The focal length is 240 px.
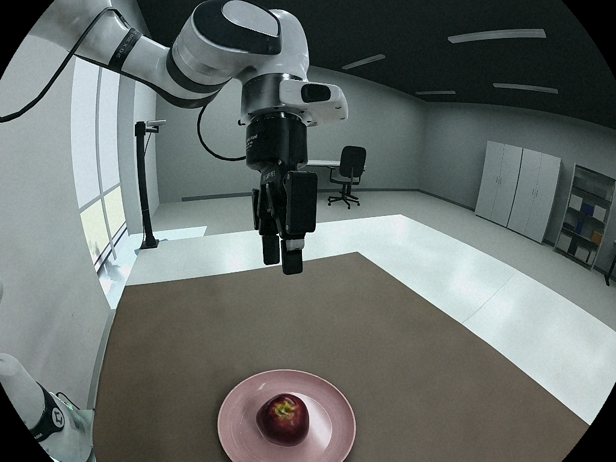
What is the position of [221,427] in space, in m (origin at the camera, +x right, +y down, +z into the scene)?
(-0.121, 0.276, 0.235)

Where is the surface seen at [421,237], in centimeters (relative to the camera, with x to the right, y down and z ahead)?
(55.1, 3.1, 105.2)

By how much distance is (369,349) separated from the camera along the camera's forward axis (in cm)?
43.0

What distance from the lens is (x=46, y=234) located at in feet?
2.078

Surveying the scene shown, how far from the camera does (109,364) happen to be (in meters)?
0.295

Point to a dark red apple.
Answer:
(292,425)

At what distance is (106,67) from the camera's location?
0.568 ft

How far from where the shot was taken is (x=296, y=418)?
22.1 centimetres

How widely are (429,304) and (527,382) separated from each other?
1.149 feet

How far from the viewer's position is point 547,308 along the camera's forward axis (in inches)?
18.96

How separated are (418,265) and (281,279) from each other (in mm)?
489

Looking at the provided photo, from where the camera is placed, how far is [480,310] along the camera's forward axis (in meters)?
0.529

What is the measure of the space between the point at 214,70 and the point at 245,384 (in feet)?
1.428

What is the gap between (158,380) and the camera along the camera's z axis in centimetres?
30.4

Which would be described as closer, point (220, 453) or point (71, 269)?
point (220, 453)

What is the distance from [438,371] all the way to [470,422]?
0.132 m

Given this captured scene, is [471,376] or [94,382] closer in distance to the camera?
[471,376]

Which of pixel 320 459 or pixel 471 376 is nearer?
pixel 320 459
